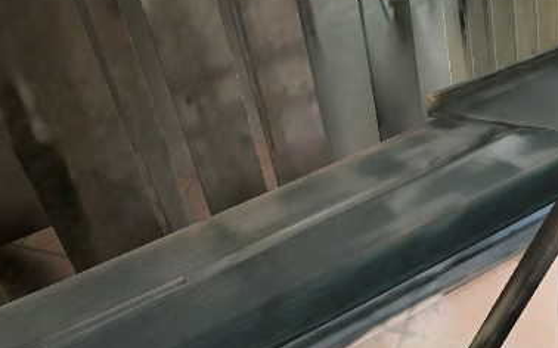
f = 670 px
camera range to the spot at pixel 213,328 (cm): 28.1
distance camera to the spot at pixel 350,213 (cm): 31.4
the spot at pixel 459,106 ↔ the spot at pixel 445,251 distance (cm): 8.3
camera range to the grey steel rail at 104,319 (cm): 29.7
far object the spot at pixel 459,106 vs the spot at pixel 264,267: spot at pixel 459,106
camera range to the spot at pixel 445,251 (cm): 31.8
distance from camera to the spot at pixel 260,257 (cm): 30.4
